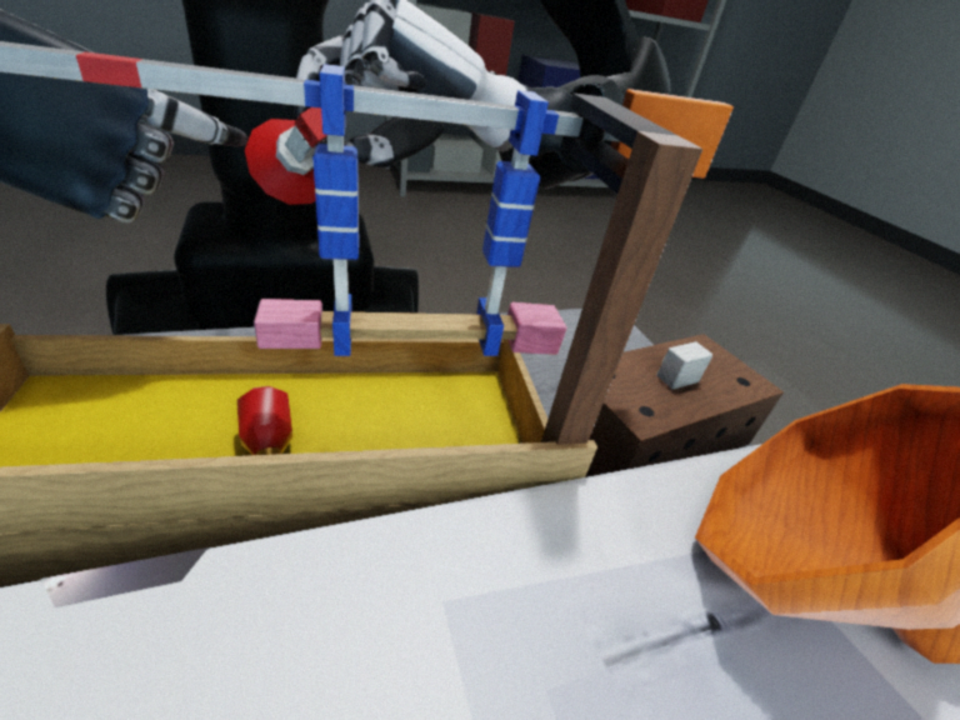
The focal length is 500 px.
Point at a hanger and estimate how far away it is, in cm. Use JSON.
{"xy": [513, 226], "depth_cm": 23.1}
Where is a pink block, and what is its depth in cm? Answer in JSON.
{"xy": [548, 326], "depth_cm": 26.9}
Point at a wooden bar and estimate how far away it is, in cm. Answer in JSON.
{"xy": [291, 315], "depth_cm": 24.2}
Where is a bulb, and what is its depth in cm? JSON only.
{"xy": [260, 424], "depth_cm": 27.6}
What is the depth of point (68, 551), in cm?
21.2
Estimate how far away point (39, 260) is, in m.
1.65
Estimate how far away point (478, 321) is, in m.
0.27
